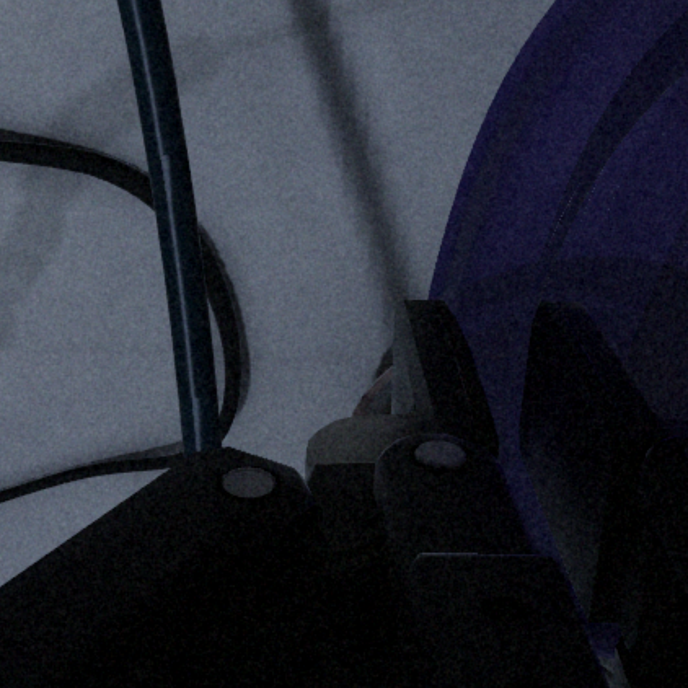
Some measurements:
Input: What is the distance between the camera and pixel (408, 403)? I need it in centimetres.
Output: 15.5 centimetres
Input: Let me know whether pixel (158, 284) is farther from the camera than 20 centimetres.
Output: Yes
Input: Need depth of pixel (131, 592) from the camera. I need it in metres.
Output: 0.103 metres
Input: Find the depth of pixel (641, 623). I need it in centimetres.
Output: 13.2 centimetres
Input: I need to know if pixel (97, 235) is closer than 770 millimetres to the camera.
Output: Yes
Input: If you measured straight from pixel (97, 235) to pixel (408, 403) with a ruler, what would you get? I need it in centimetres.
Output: 26.7 centimetres
